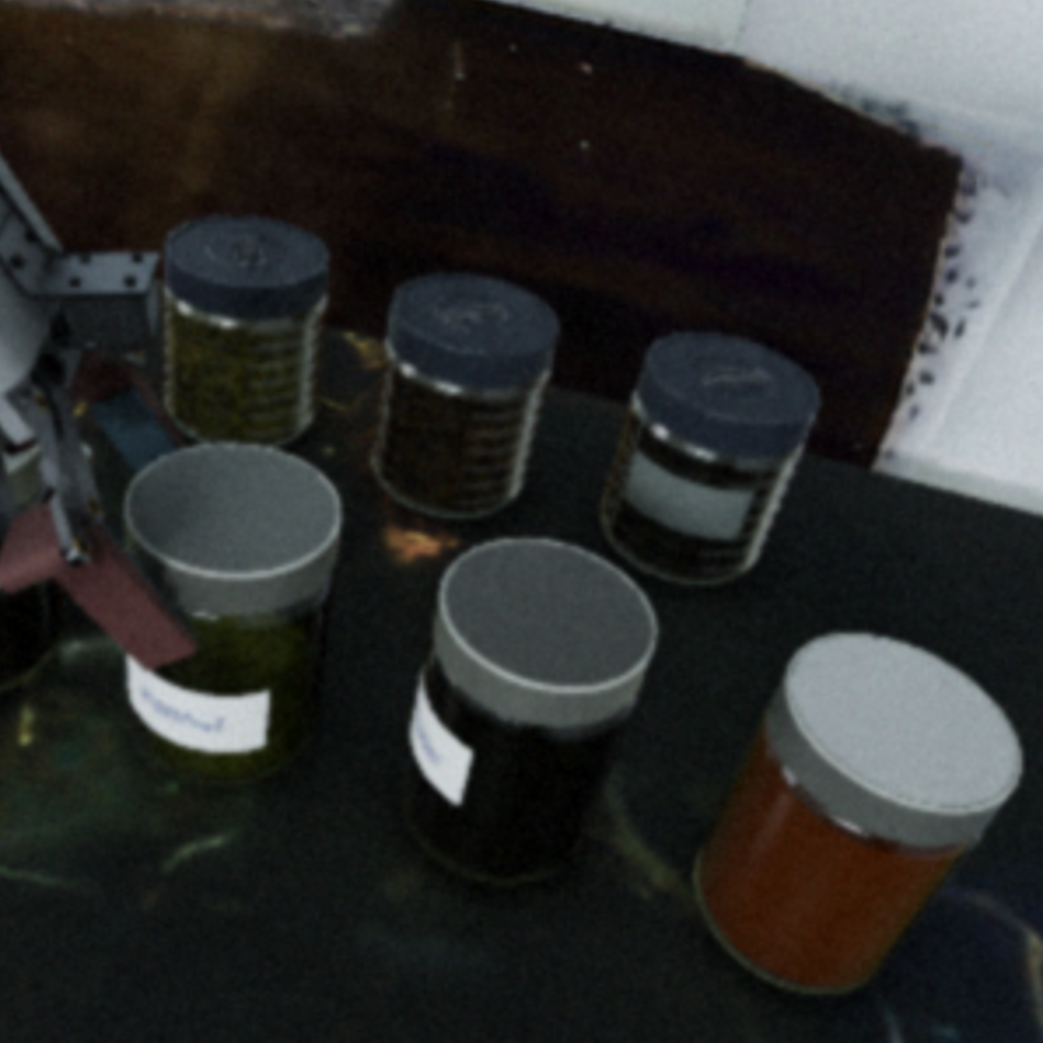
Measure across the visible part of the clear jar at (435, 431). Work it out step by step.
Actual size ≈ 8.6 cm
Opposite edges: (375, 418), (531, 452)
Apparent size = √((531 - 375)² + (452 - 418)²) = 160 px
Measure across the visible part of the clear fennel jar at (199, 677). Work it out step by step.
Actual size ≈ 7.2 cm
Opposite edges: (129, 677), (322, 677)
Apparent size = 322 - 129 = 193 px
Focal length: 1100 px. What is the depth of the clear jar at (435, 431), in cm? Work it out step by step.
Distance = focal length · actual size / apparent size = 1100 · 8.6 / 160 = 59.1 cm
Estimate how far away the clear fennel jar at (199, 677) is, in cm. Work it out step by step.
Distance = focal length · actual size / apparent size = 1100 · 7.2 / 193 = 41.0 cm
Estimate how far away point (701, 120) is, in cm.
75.8
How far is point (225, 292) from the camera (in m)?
0.563
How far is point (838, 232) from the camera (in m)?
0.773
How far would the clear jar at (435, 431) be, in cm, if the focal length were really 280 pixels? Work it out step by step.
Distance = focal length · actual size / apparent size = 280 · 8.6 / 160 = 15.1 cm
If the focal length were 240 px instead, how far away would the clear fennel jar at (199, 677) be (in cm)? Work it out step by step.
Distance = focal length · actual size / apparent size = 240 · 7.2 / 193 = 9.0 cm
